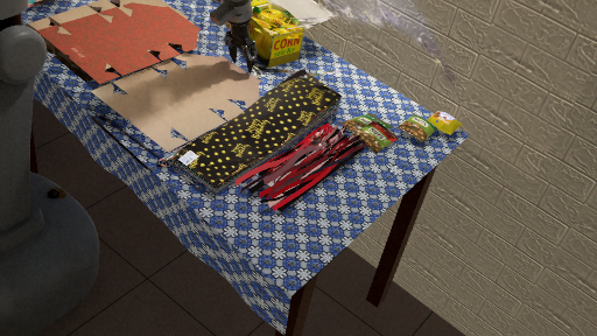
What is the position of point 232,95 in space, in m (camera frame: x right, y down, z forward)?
(-0.187, -0.207, 1.895)

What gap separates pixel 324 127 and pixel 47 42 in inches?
33.08

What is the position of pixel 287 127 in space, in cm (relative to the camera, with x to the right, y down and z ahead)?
(-2.9, -10.6, 175.3)

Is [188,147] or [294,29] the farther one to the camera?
[294,29]

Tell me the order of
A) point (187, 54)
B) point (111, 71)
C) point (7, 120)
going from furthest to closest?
point (187, 54)
point (111, 71)
point (7, 120)

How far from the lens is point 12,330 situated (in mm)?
1902

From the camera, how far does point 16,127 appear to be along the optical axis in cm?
175.0

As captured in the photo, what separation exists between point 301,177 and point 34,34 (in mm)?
732

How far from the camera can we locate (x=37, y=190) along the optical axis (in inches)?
84.77

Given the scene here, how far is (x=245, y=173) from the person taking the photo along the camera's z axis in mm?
1648

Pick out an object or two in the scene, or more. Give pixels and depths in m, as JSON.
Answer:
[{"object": "snack carton", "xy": [276, 53], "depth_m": 2.011}, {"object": "cardboard blank", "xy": [79, 13], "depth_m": 2.059}]

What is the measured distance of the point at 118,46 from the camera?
1.953 metres

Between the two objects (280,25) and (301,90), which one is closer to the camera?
(301,90)

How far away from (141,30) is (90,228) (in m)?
0.636

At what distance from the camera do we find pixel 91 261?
81.17 inches

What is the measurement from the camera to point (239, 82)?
194.7 cm

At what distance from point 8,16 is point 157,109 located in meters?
0.426

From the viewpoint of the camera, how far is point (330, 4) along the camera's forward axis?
204.3cm
